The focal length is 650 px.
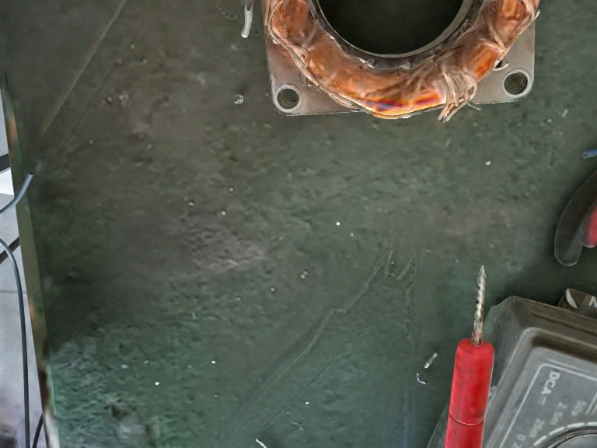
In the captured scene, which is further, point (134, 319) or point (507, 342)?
point (134, 319)

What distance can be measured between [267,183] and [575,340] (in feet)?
0.37

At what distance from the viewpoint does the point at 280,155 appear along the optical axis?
9.04 inches

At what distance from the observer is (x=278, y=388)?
10.29 inches

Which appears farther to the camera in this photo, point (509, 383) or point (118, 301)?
point (118, 301)

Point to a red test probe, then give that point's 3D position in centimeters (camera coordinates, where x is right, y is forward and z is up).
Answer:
(468,411), at (4.0, 15.3, -4.4)

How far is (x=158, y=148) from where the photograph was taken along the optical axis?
9.16 inches

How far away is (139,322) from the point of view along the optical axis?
0.843ft

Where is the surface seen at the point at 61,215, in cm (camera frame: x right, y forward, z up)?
(-8.9, 24.5, 0.3)

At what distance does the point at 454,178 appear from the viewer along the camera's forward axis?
22.7 centimetres

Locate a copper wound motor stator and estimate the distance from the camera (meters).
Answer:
[296,25], 0.164 meters

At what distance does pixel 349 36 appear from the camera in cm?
21.4

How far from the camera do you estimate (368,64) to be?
17.6 centimetres

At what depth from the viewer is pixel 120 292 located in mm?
253

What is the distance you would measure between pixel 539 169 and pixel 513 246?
0.03 metres

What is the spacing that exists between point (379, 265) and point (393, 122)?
0.174ft

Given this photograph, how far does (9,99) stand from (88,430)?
0.14m

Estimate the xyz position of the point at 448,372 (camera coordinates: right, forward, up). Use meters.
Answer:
(0.058, 0.252, -0.057)
